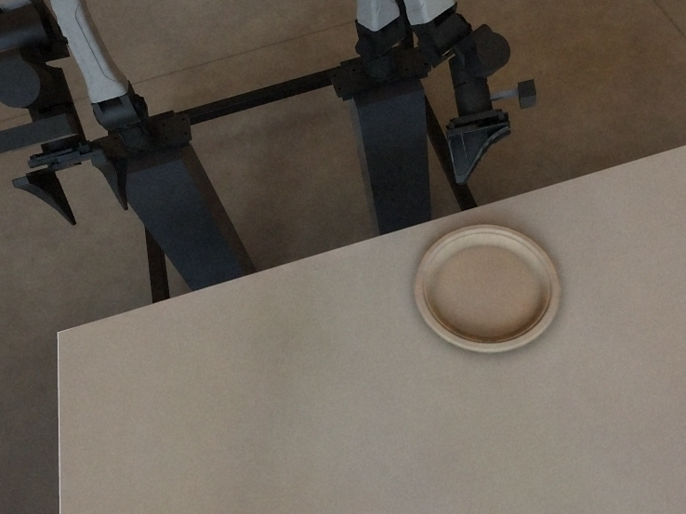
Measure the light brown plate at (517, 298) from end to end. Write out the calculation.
Actual size ≈ 22.9 cm
Opposite edges: (413, 288), (561, 288)
Size in the image = 561 - 413 = 148 px
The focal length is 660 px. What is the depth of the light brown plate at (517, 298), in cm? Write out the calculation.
Distance from the camera = focal length · actual size / size in the image = 660 · 22.9 / 148 = 102.1 cm
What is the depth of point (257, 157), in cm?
225.7
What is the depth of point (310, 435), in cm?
96.1
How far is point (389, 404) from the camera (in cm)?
97.2
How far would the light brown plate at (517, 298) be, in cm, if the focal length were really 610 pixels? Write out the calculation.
Distance from the camera = focal length · actual size / size in the image = 610 · 22.9 / 148 = 94.4 cm
